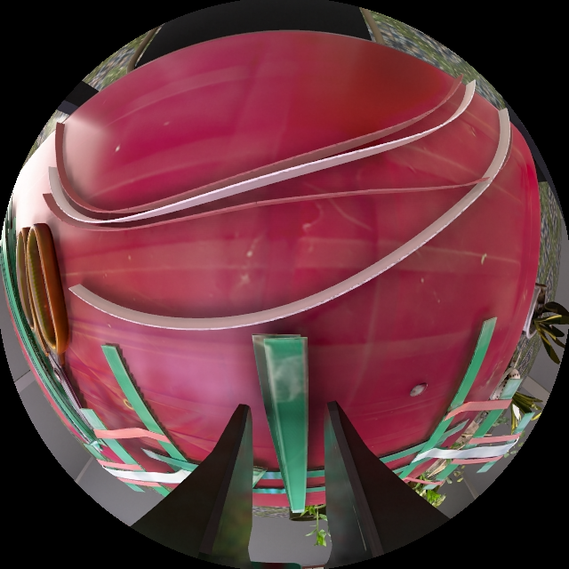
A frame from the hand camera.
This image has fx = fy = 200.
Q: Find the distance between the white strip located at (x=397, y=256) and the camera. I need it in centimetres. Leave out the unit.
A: 5.7
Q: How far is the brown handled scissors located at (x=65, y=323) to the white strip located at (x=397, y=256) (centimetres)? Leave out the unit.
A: 18.7
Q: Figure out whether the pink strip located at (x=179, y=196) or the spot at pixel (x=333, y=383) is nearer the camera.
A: pink strip located at (x=179, y=196)
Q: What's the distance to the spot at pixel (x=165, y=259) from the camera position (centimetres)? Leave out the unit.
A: 6.6
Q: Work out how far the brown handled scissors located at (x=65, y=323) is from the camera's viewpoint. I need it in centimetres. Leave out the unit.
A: 7.1
